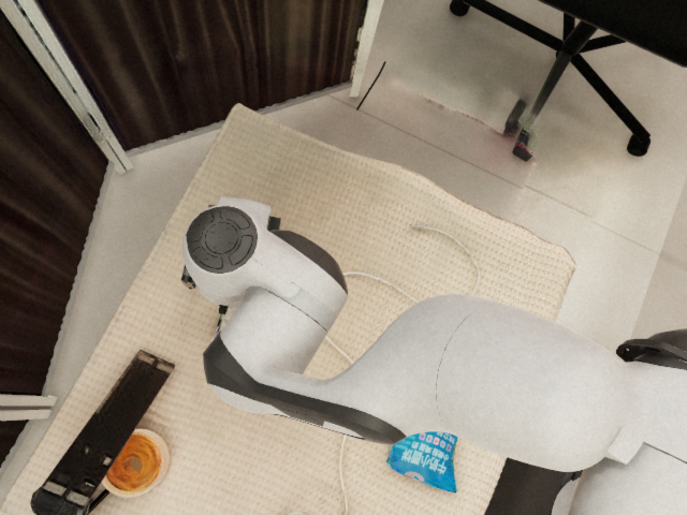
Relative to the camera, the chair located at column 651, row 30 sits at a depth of 1533 mm.
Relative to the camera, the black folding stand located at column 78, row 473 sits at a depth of 853 mm.
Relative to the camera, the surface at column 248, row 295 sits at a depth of 718 mm.
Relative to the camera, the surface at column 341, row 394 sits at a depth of 580 mm.
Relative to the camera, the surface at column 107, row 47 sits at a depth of 1296 mm.
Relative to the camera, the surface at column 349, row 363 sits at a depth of 1060 mm.
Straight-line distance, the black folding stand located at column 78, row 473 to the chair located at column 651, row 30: 1429 mm.
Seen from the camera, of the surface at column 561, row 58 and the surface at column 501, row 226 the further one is the surface at column 561, row 58.
